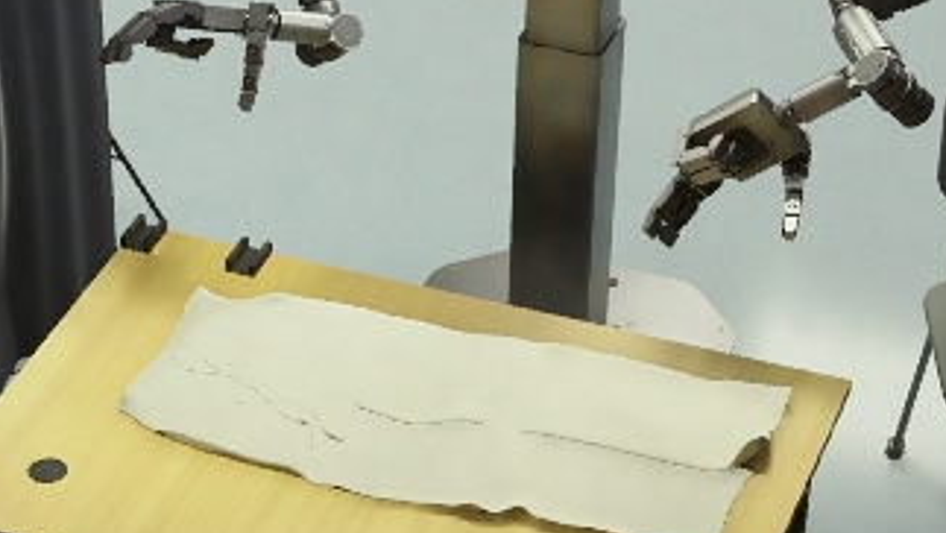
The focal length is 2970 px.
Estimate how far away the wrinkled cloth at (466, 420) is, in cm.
447.9
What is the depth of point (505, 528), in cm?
422.2
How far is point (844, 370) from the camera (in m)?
5.76
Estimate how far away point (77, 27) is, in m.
5.63
